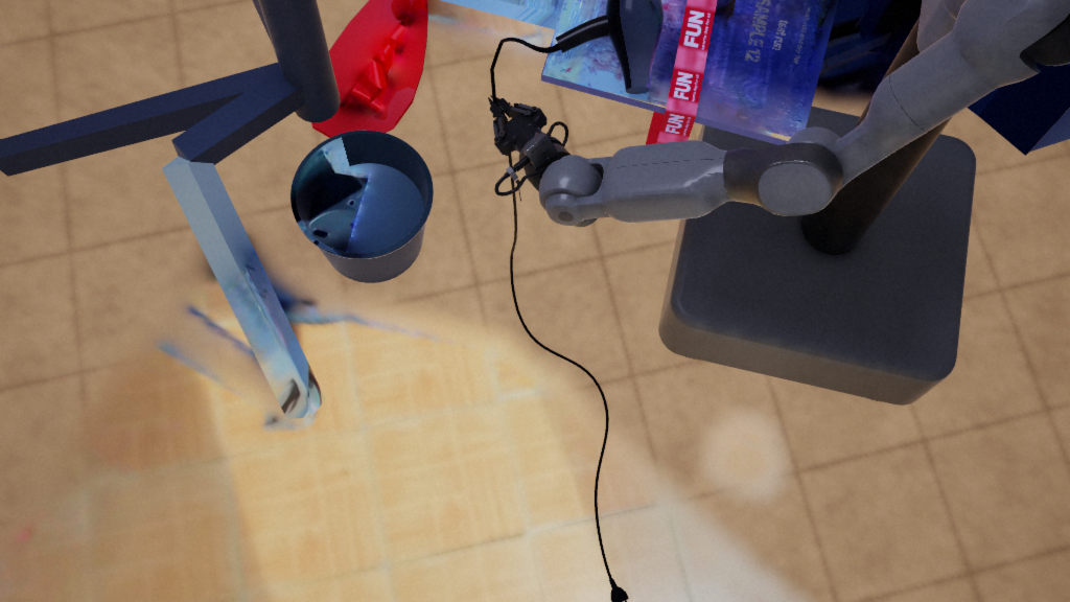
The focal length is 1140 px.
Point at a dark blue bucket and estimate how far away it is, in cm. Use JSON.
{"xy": [365, 176], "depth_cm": 254.8}
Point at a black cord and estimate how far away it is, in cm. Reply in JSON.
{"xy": [620, 595], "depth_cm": 234.6}
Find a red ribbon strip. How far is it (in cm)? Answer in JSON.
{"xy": [682, 87], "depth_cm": 172.7}
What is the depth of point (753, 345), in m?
2.323
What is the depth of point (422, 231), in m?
2.492
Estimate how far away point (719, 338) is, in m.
2.329
